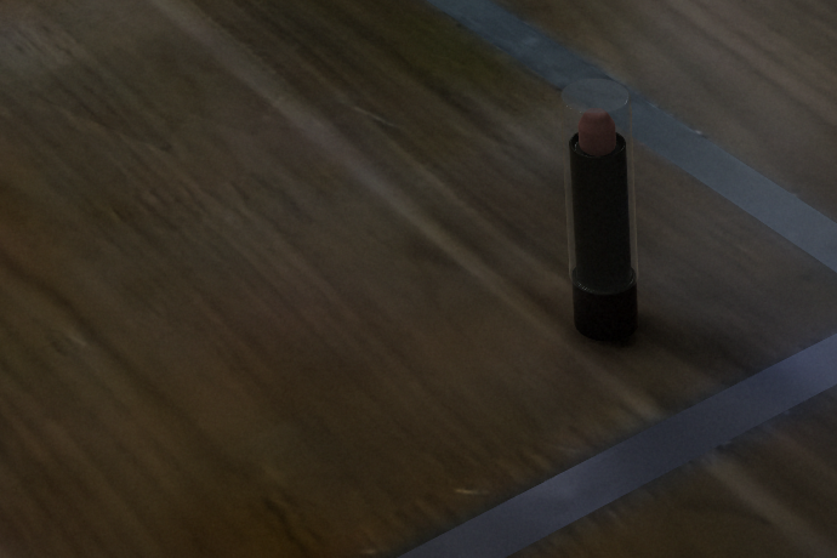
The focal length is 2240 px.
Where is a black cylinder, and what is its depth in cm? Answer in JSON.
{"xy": [598, 323], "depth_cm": 63.6}
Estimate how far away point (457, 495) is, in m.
0.588
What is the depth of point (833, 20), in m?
0.789
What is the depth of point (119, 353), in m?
0.647
